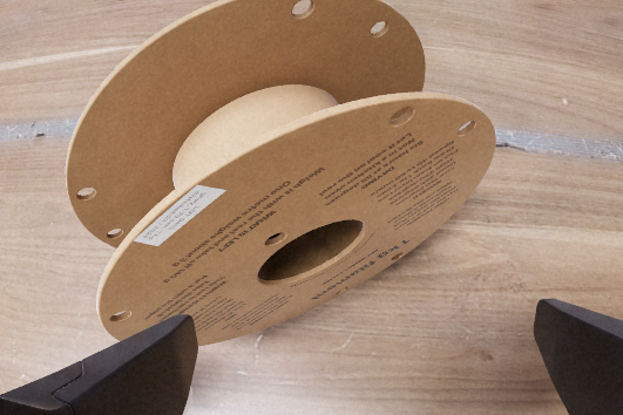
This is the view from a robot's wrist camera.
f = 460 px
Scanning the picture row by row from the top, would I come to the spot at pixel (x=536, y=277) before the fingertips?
Yes.
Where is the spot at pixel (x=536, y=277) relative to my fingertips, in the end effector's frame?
Measured from the fingertips in the gripper frame, the spot at pixel (x=536, y=277) lies 13.6 centimeters to the right, 6.3 centimeters down and 18.2 centimeters forward.
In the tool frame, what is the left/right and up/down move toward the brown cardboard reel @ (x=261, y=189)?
Go 3.1 centimeters to the left and 2.7 centimeters up.
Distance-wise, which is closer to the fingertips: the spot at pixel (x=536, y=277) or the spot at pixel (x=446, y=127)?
The spot at pixel (x=446, y=127) is the closer one.
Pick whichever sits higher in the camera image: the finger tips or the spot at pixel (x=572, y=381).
The finger tips are higher in the camera image.
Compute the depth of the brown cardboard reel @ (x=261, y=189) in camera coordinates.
Estimated at 14.0 centimeters.
